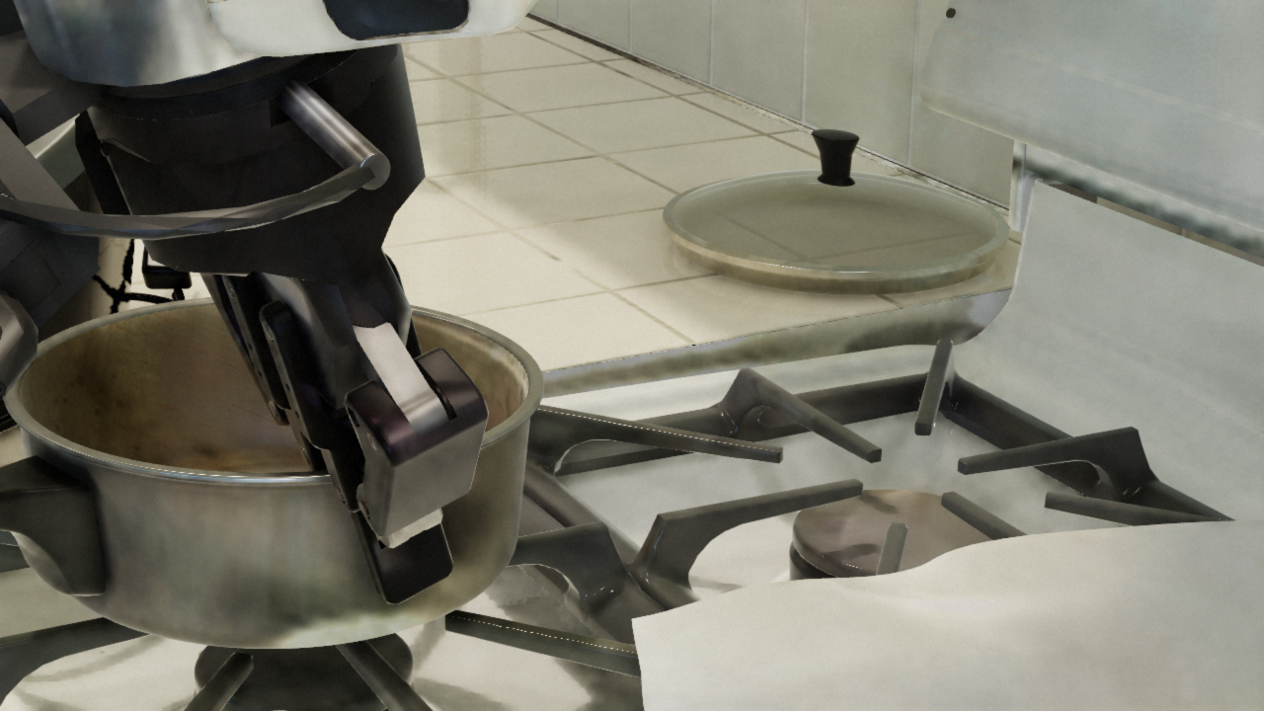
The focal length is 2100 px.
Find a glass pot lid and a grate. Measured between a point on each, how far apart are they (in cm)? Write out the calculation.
Glass pot lid: at (947, 230), depth ≈ 100.4 cm
Grate: at (1121, 452), depth ≈ 79.8 cm
Difference in the image plane ≈ 10.3 cm
Depth difference = 100.4 − 79.8 = 20.6 cm
Straight-line distance = √(difference in the image plane² + depth difference²) = √(10.3² + 20.6²) = 23.0 cm
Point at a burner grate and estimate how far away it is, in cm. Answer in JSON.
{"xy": [545, 554], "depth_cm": 68.9}
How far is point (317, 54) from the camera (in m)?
0.462
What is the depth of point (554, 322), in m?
0.939
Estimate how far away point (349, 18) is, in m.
0.437
